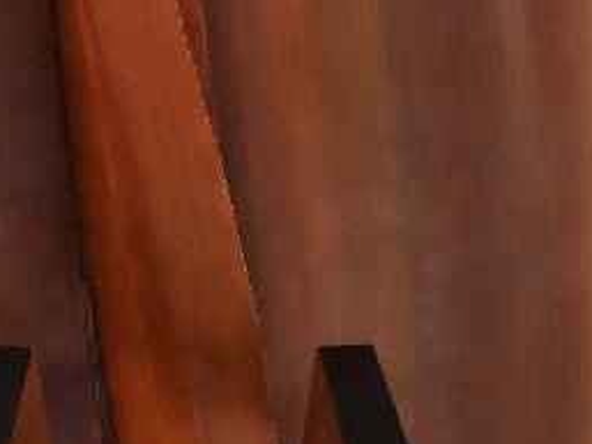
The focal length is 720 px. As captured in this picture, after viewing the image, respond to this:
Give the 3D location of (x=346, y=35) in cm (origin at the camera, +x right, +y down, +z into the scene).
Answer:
(1.1, -3.7, 14.1)

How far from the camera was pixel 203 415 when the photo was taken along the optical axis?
106 mm

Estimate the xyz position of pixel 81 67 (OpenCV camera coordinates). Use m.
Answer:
(-0.036, -0.026, 0.114)

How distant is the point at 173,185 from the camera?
0.102 metres

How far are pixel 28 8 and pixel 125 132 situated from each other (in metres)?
0.040

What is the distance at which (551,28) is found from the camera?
168 mm

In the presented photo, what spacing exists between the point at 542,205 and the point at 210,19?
9.3 centimetres

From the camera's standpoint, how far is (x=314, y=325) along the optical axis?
142mm

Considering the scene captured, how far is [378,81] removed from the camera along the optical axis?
0.476ft

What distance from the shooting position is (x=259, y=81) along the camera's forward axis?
0.436 ft

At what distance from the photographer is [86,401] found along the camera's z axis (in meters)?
0.129

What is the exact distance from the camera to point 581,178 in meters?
0.175

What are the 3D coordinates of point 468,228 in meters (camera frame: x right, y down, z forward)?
(0.039, 0.002, 0.158)

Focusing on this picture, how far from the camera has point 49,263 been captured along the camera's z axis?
12.4 cm
